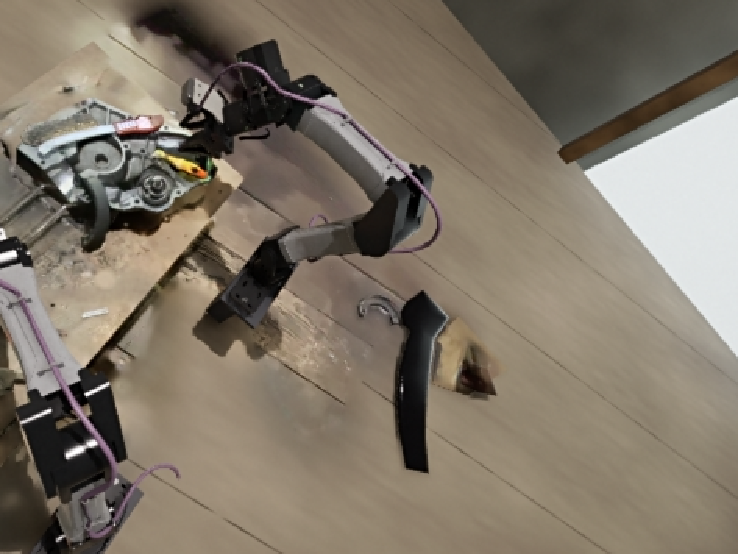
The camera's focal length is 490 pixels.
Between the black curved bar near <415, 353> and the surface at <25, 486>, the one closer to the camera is the surface at <25, 486>.
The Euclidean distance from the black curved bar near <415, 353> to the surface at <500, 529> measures 1.9 feet.
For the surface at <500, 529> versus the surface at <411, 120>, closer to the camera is the surface at <500, 529>.
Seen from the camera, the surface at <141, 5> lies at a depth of 4.8 feet.
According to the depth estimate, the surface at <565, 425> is 6.7 feet from the camera.
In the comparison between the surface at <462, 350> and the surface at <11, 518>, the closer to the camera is the surface at <11, 518>.
